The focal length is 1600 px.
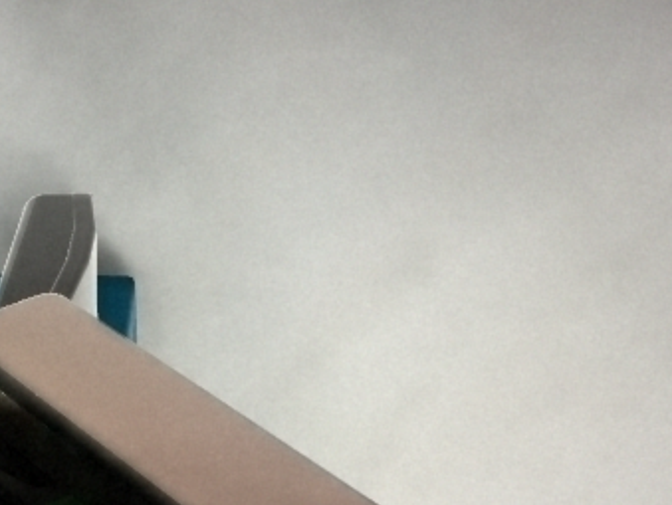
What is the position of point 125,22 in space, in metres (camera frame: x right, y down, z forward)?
(-0.033, -0.036, 0.247)

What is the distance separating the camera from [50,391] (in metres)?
0.102

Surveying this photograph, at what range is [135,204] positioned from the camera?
0.853ft

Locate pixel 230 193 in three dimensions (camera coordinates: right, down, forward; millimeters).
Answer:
(-17, -10, 260)

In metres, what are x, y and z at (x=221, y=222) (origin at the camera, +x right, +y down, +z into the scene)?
(-0.019, -0.005, 0.262)

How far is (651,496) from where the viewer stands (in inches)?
11.40

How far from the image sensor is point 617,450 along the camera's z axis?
0.285 meters

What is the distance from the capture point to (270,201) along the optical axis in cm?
26.1

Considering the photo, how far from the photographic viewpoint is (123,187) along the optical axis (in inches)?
10.18

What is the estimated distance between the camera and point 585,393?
0.280 metres

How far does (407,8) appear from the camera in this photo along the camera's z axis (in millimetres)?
249

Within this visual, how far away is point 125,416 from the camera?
9.9cm
